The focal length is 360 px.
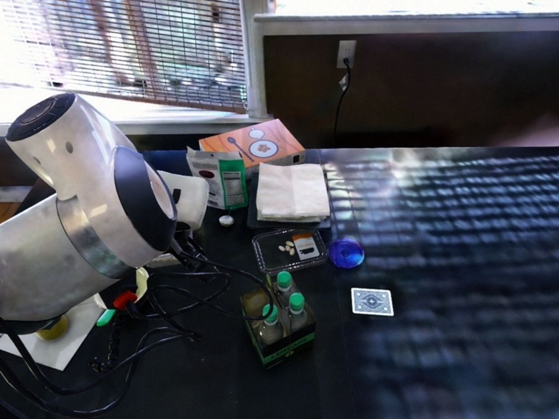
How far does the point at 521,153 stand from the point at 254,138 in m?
0.88

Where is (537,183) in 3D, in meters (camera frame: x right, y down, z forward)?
(0.775, -0.078, 1.084)

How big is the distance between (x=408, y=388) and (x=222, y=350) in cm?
36.7

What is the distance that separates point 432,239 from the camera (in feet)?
3.07

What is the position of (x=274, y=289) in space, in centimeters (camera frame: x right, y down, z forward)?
(-0.8, 14.3, 64.6)

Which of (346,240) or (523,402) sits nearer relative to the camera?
(523,402)

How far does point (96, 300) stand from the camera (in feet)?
2.44

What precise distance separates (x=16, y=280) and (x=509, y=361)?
0.83m

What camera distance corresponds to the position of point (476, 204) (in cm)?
102.4

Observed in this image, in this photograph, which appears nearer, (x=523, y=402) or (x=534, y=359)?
(x=523, y=402)

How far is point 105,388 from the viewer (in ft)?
2.25

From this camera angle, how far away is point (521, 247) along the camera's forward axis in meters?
0.92

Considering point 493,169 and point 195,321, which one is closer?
point 195,321

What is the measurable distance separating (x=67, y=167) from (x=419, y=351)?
0.71 metres

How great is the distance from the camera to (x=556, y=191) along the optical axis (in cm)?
106.0

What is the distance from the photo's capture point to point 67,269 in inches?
11.32

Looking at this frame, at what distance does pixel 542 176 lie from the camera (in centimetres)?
110.6
